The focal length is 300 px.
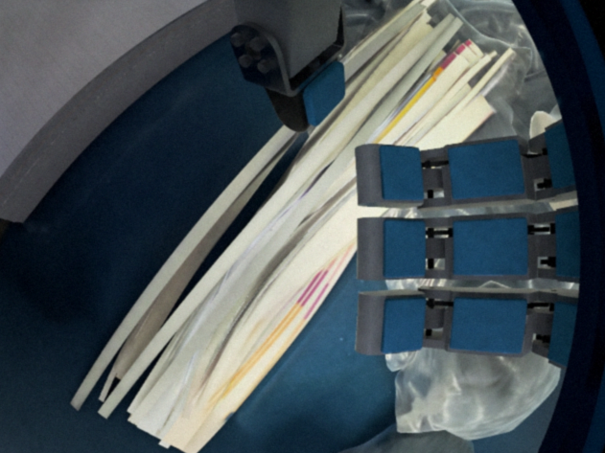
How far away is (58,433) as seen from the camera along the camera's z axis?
18.0cm

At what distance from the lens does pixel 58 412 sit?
0.185 meters

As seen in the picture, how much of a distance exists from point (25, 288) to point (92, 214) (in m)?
0.105

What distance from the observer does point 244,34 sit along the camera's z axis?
0.070m

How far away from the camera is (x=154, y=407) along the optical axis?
0.217 metres

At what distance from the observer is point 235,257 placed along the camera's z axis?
21.7 cm

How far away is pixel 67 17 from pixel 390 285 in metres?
0.393

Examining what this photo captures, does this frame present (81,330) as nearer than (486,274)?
No

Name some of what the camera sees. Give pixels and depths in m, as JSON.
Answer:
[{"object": "long thin strip", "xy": [233, 296], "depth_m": 0.218}]

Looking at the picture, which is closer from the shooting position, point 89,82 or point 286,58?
point 286,58

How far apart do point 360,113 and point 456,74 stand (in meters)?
0.121

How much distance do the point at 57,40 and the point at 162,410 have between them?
1.085 feet

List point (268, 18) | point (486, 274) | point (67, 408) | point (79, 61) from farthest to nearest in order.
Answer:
point (67, 408) > point (79, 61) > point (486, 274) > point (268, 18)

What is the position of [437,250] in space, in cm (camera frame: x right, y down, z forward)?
(5.8, 1.0, 11.9)

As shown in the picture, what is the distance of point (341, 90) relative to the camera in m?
0.104

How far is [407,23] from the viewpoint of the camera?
0.240m

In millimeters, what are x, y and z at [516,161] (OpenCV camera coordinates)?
(84, -25, 93)

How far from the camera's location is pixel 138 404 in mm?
212
